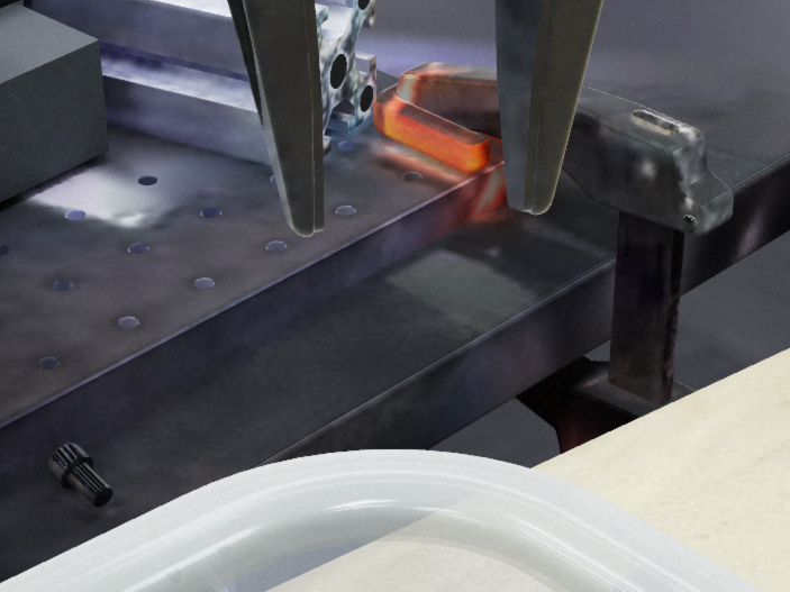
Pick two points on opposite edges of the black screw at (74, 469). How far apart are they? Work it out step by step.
Physical size: about 1.8 cm
Opposite edges: (55, 450), (107, 503)
Size in the image = sqrt((107 - 55)^2 + (503 - 450)^2) = 74 px
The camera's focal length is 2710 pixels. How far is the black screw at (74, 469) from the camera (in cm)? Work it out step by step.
Depth = focal length * physical size / size in the image = 2710 * 1.8 / 74 = 65.9 cm
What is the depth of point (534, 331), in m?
0.707
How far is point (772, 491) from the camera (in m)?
0.595
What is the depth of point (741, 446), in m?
0.610
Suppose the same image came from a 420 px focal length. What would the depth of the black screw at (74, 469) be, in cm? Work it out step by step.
Depth = focal length * physical size / size in the image = 420 * 1.8 / 74 = 10.2 cm
